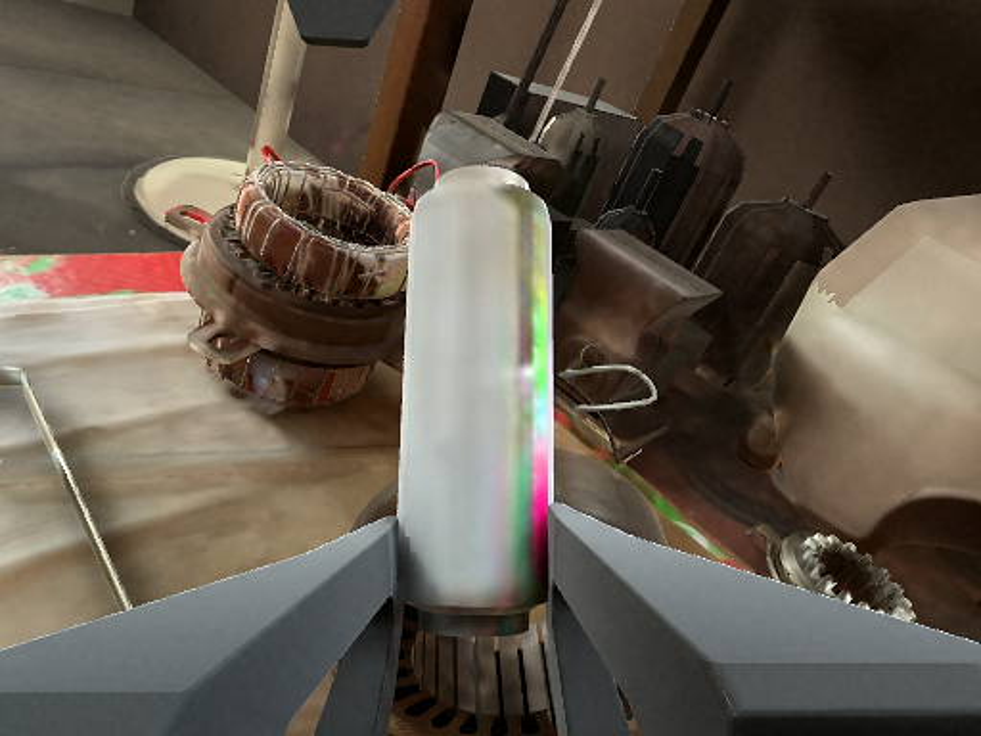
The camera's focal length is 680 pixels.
What width must the gripper clear to close on the white thread roll? Answer in a sentence.
Answer: The white thread roll is roughly 0.025 m across.
What's your best estimate of how long the white thread roll is? Answer in a sentence.
Answer: The true length of the white thread roll, not its pixel size, is 0.074 m.
I'd like the distance from the camera to the white thread roll. Answer in a sentence.
Answer: From the viewpoint of this photo, the white thread roll is 0.108 m away.
